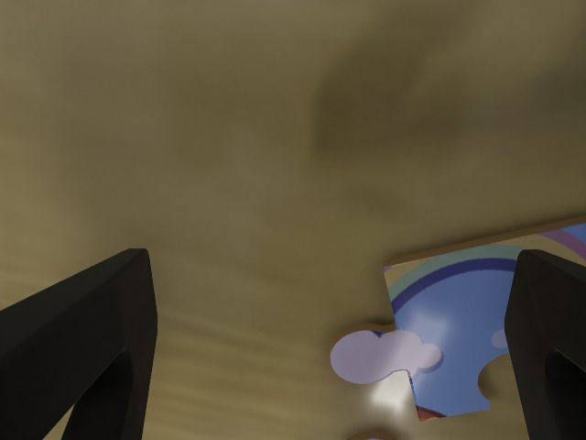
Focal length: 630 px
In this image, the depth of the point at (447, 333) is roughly 12.7 cm.
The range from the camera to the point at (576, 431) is 7.5 cm.
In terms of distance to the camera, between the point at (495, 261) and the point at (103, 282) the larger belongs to the point at (495, 261).
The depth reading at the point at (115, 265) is 7.6 cm.
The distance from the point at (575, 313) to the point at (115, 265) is 5.4 cm.
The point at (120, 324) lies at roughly 7.4 cm from the camera.
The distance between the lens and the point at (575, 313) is 7.0 cm.
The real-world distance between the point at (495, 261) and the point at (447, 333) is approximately 1.9 cm.
